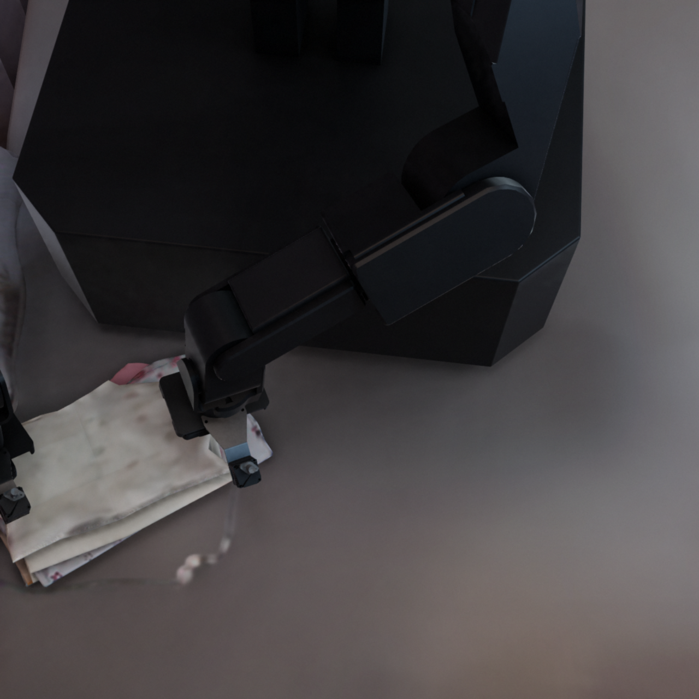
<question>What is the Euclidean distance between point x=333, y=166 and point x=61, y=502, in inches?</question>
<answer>About 18.7 inches, straight-line.</answer>
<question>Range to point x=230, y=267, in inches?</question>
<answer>41.4 inches or so.</answer>
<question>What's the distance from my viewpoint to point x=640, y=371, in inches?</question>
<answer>48.6 inches.</answer>
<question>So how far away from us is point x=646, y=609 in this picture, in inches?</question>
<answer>Point x=646, y=609 sits about 43.7 inches away.</answer>
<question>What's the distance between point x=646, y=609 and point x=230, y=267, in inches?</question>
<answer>Around 23.5 inches.</answer>
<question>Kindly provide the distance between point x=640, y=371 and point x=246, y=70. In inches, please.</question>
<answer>My estimate is 23.6 inches.</answer>
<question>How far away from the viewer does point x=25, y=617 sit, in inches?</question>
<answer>Maybe 43.3 inches.</answer>
